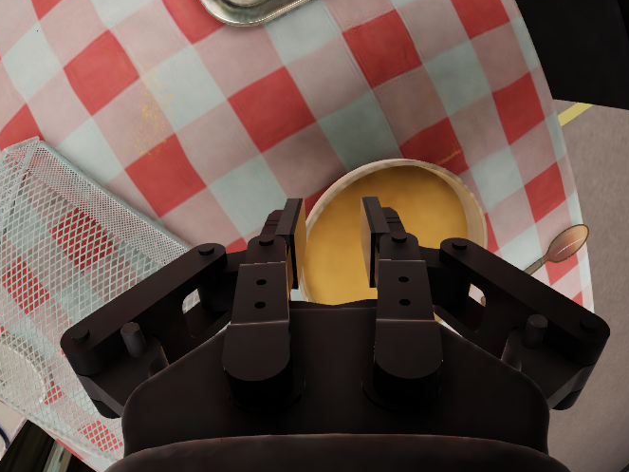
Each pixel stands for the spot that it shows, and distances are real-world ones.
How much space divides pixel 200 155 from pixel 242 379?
0.191m

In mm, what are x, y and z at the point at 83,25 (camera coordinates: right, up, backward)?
(-150, 128, -178)

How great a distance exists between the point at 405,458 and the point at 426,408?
0.119 ft

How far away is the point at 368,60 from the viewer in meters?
0.214

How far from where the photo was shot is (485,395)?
0.060m

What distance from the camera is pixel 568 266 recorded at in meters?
0.310

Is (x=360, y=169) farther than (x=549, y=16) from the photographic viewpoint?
No

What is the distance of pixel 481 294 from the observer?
300 millimetres

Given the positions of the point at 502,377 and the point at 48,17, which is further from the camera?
the point at 48,17

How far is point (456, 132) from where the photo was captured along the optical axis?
24.1cm

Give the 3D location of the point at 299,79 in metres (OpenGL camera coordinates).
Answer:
(-0.010, 0.095, -0.214)

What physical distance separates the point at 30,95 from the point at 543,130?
38.1 cm

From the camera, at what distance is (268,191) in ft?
0.783

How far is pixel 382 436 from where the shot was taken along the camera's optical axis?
0.031 meters

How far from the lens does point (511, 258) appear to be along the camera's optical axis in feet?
0.956

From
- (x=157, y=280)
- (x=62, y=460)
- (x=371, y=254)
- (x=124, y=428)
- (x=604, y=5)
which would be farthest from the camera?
(x=62, y=460)

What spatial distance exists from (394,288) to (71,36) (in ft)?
0.793
